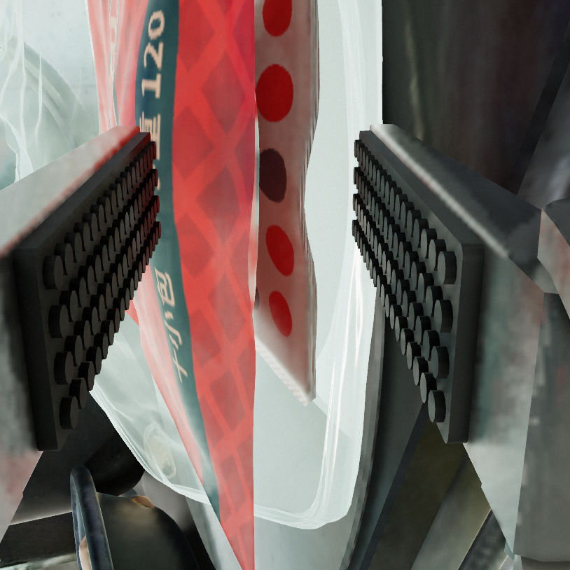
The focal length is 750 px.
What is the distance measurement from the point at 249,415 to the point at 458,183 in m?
0.08

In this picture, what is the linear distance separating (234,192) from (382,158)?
0.04m

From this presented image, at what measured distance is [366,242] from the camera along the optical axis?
124 millimetres

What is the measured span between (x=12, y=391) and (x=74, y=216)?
0.071ft

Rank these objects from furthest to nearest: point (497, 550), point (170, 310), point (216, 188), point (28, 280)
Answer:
point (497, 550)
point (170, 310)
point (216, 188)
point (28, 280)

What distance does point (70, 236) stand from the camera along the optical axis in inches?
2.93

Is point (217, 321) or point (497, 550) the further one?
point (497, 550)

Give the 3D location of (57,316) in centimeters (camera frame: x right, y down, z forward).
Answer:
(-2.1, 0.3, 6.8)

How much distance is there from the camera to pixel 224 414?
163 mm

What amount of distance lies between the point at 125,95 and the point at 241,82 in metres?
0.05

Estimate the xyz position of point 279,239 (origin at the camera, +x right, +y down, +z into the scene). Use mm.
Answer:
(-1, -11, 185)

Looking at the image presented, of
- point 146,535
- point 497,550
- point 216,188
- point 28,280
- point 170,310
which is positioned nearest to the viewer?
point 28,280

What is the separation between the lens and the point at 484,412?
6.6cm

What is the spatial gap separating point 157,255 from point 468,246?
0.11m

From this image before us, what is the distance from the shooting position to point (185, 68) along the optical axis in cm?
14.6

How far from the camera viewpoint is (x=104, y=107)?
30.3 centimetres

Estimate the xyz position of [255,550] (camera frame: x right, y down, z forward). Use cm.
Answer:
(-1.1, 10.3, 29.1)

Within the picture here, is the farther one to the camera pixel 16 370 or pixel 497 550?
pixel 497 550

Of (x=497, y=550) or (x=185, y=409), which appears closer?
(x=185, y=409)

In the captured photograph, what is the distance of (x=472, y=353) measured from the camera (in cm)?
6.9

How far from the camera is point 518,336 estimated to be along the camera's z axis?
57 mm

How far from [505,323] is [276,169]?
0.12 metres

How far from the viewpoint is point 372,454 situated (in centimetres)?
18.0
